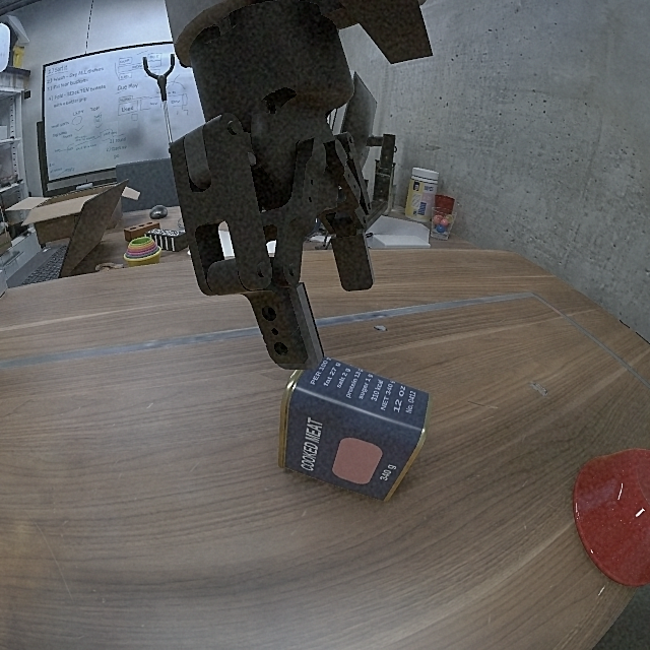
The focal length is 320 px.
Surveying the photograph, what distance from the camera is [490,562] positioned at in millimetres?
178

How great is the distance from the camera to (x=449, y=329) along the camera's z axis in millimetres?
450

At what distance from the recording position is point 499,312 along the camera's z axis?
513 millimetres

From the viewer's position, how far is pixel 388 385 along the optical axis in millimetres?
203

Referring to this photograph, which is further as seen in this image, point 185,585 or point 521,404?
point 521,404

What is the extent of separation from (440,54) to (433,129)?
1.143 ft

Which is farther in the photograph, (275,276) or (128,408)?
(128,408)

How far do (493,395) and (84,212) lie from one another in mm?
786

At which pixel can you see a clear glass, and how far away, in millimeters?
(445, 215), 967 millimeters

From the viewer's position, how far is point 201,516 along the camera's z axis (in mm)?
201

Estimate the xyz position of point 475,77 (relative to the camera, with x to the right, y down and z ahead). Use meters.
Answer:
(0.534, -0.875, 0.826)

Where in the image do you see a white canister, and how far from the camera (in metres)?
(421,196), 1.145 metres

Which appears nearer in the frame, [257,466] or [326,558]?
[326,558]

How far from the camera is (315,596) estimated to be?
16.0 cm

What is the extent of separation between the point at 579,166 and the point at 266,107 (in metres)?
0.91

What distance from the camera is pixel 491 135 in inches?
33.64

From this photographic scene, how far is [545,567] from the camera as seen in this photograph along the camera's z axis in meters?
0.17

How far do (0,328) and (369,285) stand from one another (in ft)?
1.88

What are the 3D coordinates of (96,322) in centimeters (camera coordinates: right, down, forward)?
(-32.7, -0.4, 38.6)
